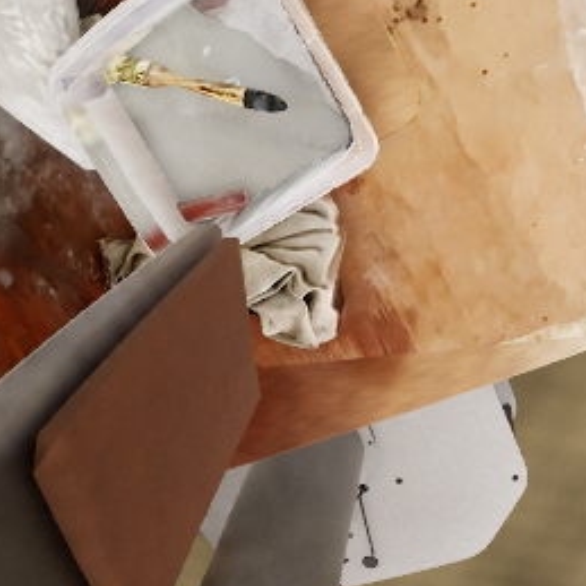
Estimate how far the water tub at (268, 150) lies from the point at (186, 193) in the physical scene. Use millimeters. about 69 mm
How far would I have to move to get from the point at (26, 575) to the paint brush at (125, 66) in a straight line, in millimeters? about 446 mm
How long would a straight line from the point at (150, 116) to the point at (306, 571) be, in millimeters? about 486 mm
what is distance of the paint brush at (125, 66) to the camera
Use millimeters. about 439 mm
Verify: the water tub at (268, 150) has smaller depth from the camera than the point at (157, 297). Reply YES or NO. NO
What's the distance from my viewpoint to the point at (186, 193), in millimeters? about 469 mm
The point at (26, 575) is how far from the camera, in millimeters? about 42 mm
